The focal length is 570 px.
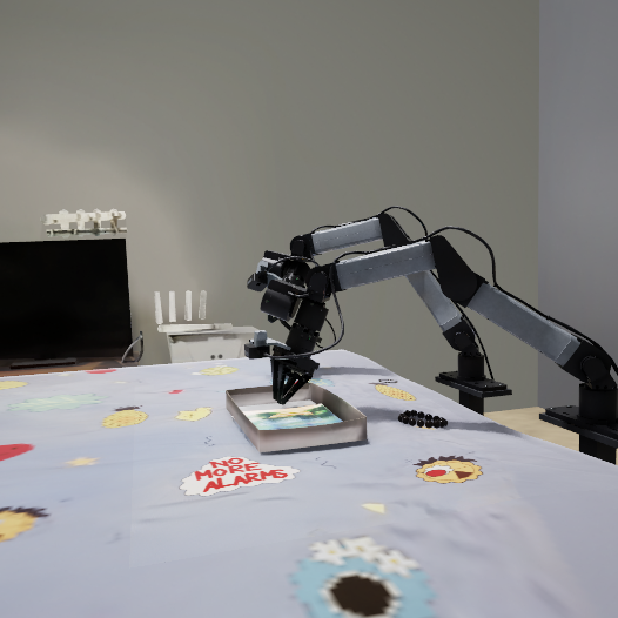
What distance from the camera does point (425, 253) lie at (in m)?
1.03

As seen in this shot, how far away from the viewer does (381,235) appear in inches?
55.20

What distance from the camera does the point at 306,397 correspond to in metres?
1.21

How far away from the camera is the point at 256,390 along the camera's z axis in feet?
3.87

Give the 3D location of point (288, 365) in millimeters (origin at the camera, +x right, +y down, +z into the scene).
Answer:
(-39, 108, 1074)

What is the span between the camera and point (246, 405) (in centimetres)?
117.4

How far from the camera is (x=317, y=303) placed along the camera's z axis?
1100mm

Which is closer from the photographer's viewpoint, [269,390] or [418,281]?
[269,390]

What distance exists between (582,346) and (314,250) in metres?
0.69

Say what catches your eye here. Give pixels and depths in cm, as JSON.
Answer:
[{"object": "black large bead bracelet", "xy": [408, 421], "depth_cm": 101.9}, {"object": "grey cardboard box lid", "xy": [247, 396], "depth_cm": 117.4}]

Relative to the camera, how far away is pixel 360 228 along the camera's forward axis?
142.3cm

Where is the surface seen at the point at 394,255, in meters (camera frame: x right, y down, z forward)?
(0.157, -0.099, 1.051)

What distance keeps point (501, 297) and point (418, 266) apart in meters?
0.15

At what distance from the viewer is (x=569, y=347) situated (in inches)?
38.78

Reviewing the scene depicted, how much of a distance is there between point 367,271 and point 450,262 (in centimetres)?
15.3

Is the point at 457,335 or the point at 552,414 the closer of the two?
the point at 552,414

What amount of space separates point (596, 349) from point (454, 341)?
0.42 meters
